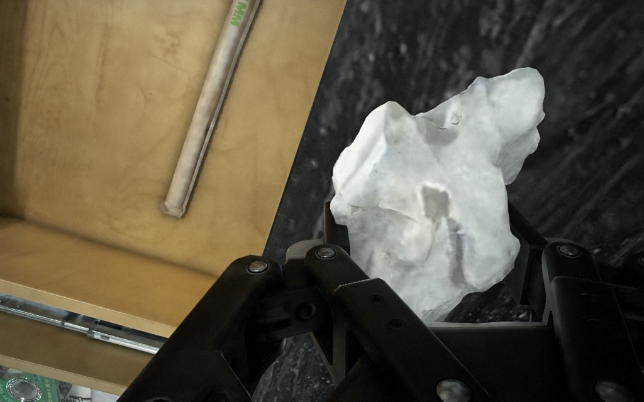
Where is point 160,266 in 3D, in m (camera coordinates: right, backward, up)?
(-0.148, -0.408, -0.060)

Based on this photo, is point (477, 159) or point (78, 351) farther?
point (78, 351)

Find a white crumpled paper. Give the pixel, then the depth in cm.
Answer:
(427, 249), 12.7 cm

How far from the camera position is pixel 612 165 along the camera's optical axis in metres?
0.22

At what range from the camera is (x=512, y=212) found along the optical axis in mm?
150

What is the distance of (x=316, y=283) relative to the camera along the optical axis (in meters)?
0.11

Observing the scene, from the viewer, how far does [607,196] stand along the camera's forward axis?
0.738ft

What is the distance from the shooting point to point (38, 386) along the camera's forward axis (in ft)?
1.47

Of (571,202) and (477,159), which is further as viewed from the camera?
(571,202)

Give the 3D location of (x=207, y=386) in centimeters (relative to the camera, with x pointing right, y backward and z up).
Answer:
(-2.0, -7.8, -3.3)

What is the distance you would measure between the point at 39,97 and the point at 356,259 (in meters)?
0.33

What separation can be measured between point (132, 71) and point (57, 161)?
106mm

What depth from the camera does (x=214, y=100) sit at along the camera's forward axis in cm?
34.9

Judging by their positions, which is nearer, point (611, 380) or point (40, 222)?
point (611, 380)

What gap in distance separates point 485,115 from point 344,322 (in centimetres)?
7.1

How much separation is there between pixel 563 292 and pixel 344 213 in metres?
0.06

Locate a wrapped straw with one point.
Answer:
(229,39)

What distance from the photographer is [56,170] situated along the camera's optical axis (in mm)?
382

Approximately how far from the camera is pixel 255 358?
11.6 cm
